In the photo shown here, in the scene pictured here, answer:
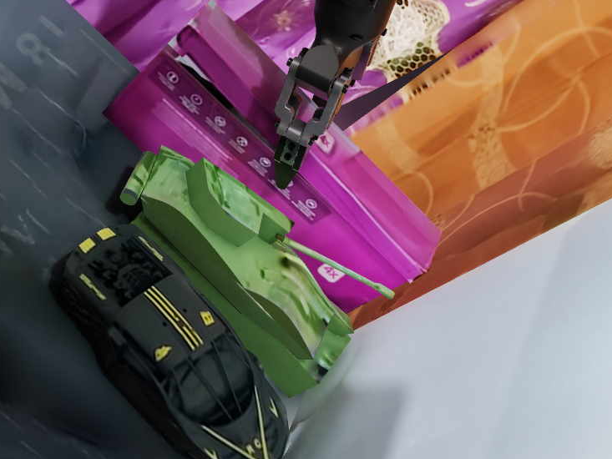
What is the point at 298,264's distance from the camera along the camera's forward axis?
2.379 feet

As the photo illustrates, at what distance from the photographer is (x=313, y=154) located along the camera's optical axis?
0.698 metres

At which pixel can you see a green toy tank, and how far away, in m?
(285, 330), 0.709 m

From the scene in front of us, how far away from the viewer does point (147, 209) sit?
698 mm

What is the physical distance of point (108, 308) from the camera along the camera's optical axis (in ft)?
2.086

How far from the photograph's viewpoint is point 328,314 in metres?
0.734

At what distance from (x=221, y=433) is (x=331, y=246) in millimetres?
173

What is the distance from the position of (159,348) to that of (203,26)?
0.225m

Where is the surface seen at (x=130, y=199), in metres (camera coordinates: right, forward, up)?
(-0.124, 0.692, 0.022)

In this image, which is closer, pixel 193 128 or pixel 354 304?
pixel 193 128

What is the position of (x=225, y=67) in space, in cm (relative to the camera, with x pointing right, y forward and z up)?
(-5.6, 67.8, 11.2)

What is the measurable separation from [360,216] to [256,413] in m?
0.160

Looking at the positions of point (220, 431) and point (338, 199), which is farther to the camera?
point (338, 199)

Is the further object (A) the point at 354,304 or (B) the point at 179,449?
(A) the point at 354,304

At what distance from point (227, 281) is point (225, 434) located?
0.363ft

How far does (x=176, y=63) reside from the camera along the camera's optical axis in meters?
0.695

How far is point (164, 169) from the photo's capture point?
2.302 ft

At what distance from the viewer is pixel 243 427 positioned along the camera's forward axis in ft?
2.212
